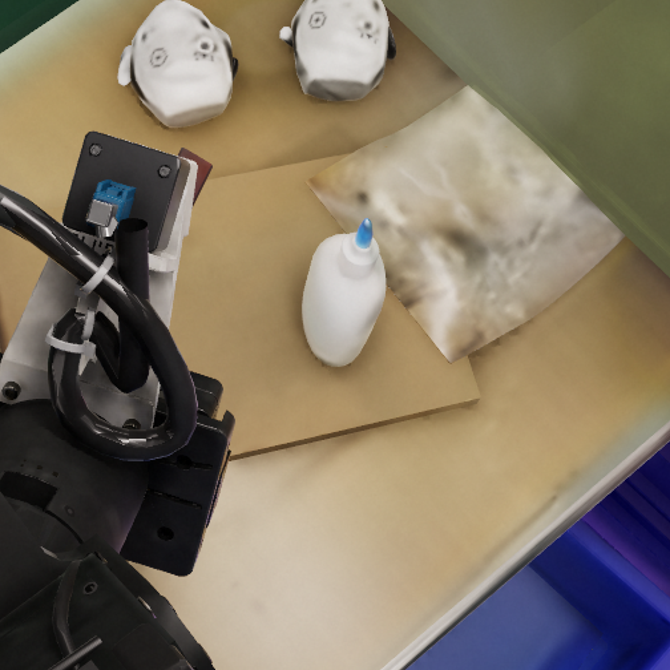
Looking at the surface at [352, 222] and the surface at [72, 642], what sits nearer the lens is the surface at [72, 642].
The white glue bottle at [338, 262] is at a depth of 56.5cm.
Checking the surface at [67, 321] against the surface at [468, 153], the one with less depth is the surface at [67, 321].
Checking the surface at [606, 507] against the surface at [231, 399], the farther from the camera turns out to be the surface at [606, 507].
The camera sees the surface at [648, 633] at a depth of 123.1cm.
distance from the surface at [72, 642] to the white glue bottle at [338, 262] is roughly 28.9cm
